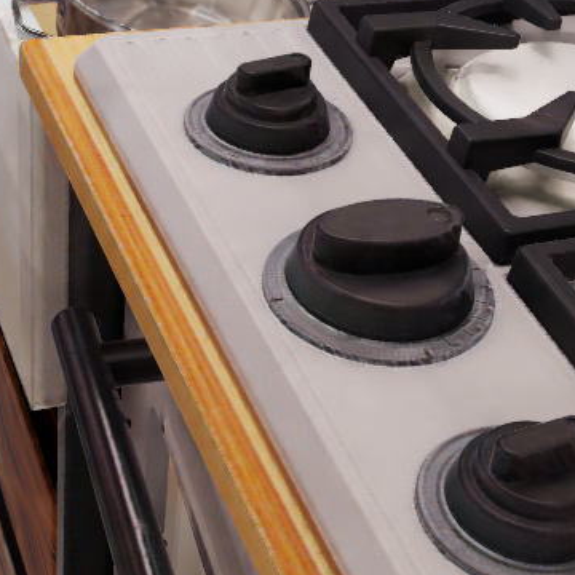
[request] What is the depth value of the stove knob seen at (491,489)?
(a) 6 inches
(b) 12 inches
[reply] b
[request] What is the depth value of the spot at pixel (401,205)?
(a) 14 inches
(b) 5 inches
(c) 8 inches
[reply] a
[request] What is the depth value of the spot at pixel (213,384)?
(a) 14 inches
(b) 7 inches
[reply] a
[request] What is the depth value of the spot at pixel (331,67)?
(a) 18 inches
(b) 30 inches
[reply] a
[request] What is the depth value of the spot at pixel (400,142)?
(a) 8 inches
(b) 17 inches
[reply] b
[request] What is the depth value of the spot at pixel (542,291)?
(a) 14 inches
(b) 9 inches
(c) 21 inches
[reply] a
